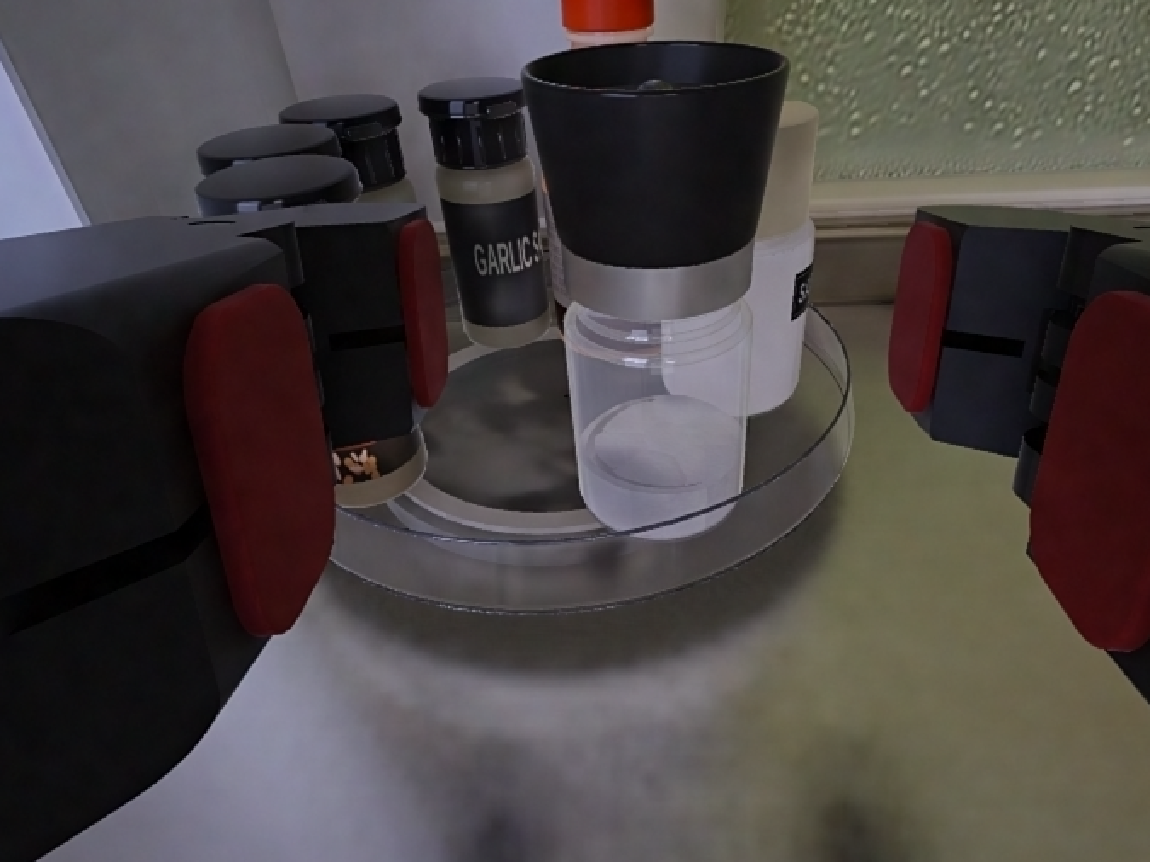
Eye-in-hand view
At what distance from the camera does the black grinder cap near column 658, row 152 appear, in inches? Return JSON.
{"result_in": 6.0}
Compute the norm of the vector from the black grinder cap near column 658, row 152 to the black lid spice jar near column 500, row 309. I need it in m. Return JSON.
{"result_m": 0.168}
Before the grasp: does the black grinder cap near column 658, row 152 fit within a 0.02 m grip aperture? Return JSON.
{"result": false}
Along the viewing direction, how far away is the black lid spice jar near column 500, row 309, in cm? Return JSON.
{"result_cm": 30.9}
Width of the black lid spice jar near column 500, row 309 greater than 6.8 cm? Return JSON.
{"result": false}
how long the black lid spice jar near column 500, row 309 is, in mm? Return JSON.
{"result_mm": 73}
